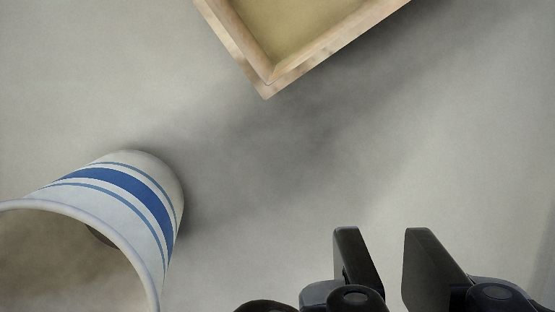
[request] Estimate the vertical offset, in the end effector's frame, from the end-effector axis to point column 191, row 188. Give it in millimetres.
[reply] down: 37 millimetres
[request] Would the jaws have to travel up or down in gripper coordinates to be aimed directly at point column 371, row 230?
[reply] down
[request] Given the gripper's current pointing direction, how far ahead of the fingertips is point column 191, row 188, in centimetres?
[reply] 17 centimetres
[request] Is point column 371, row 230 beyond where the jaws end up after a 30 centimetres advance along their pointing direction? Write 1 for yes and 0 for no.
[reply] 0
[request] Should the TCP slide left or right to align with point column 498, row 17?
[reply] right
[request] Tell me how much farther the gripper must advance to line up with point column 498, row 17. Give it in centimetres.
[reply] 15 centimetres
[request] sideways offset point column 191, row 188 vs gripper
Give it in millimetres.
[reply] left: 64 millimetres
